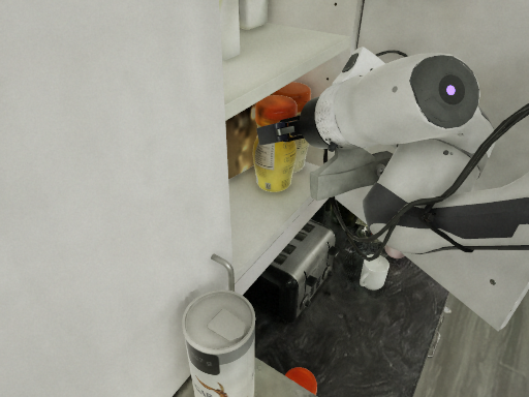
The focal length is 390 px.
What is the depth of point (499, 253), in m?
0.557
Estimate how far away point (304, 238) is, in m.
1.193
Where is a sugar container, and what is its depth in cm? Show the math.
Location: (217, 374)
Opposite edges: (185, 343), (253, 343)
Span in pixels = 253 - 185 = 68 px
Actual span: about 7.1 cm
Distance from the camera = focal length * actual span / span in pixels = 390 * 7.1 / 68 = 40.7 cm
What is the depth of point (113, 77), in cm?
27.4
